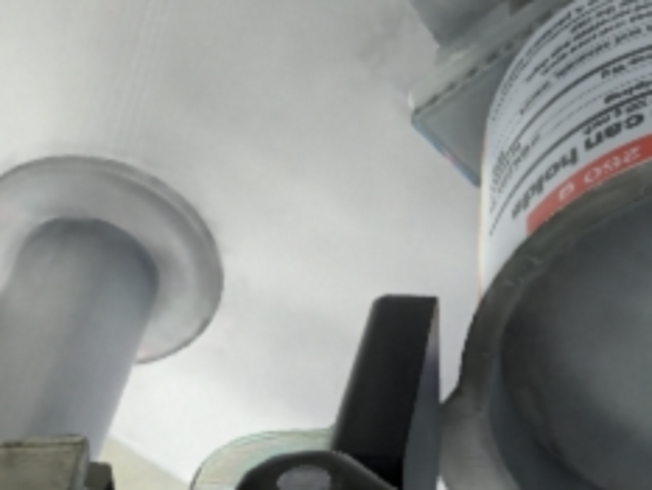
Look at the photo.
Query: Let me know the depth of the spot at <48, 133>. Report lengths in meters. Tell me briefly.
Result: Looking through the camera, the spot at <48, 133> is about 0.25 m away.
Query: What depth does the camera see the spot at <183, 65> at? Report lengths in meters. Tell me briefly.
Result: The depth of the spot at <183, 65> is 0.24 m.
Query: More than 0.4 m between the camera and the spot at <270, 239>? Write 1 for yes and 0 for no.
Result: 0
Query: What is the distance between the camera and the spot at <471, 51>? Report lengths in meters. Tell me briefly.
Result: Measured from the camera, the spot at <471, 51> is 0.21 m away.
